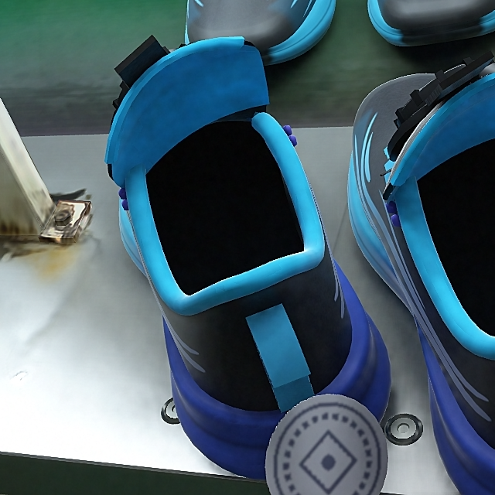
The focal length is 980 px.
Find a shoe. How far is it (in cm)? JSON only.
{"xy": [232, 223], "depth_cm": 49.1}
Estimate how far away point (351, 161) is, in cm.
50.5
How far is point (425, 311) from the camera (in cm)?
36.4
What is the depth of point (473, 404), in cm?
34.6
